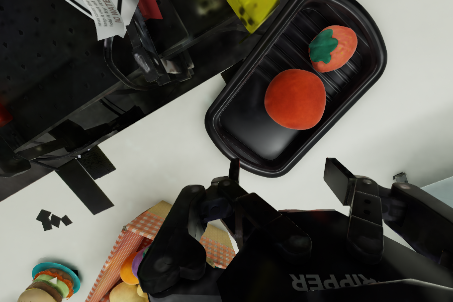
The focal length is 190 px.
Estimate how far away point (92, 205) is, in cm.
36.2
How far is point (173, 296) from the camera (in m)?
0.067
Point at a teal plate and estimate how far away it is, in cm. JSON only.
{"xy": [48, 265], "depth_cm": 39.8}
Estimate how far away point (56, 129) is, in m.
0.308
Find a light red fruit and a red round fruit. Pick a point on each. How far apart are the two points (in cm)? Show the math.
Light red fruit: pixel (330, 40), depth ≈ 22.9 cm
Red round fruit: pixel (295, 93), depth ≈ 22.3 cm
Offset across the image ≈ 7.7 cm
Depth offset = 22.9 − 22.3 = 0.6 cm
Total distance = √(offset across the image² + depth offset²) = √(7.7² + 0.6²) = 7.7 cm
